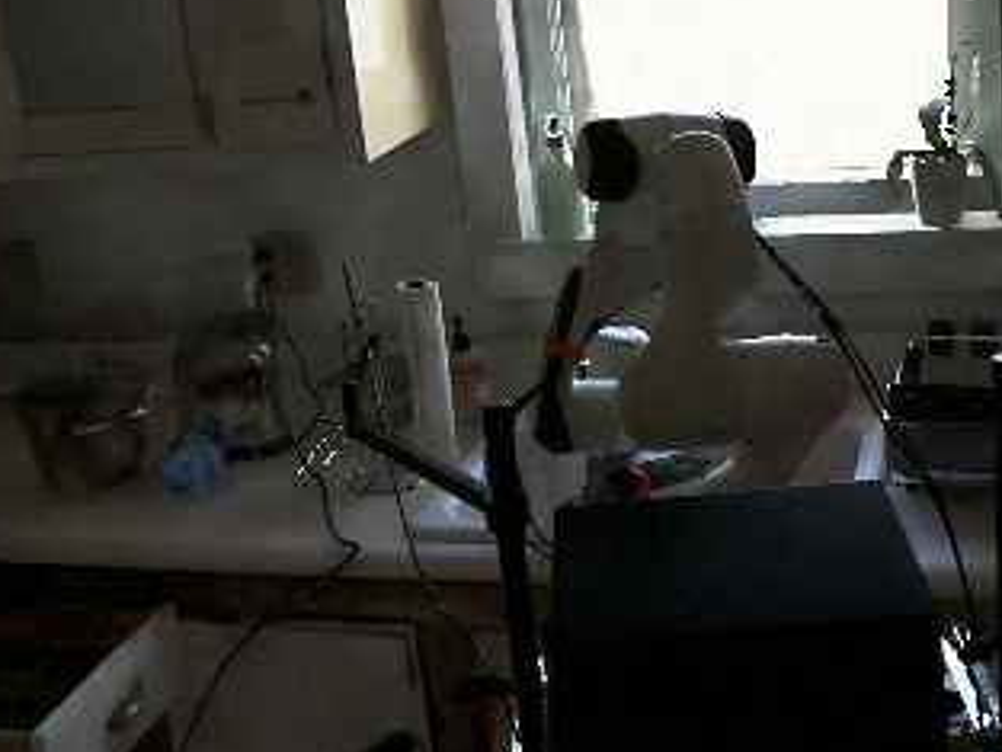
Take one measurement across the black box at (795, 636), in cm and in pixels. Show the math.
Real size ≈ 30.9 cm
Endpoints: (547, 655), (941, 626)
Size in pixels = √((941 - 547)² + (655 - 626)²) = 395 px
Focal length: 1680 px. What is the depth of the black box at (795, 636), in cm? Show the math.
Distance from the camera = focal length × real size / size in pixels = 1680 × 30.9 / 395 = 131.4 cm
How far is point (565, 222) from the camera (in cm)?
265.0
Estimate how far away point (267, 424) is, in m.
2.602
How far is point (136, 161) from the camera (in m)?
2.512
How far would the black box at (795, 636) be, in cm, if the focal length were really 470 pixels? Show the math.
Distance from the camera = focal length × real size / size in pixels = 470 × 30.9 / 395 = 36.8 cm
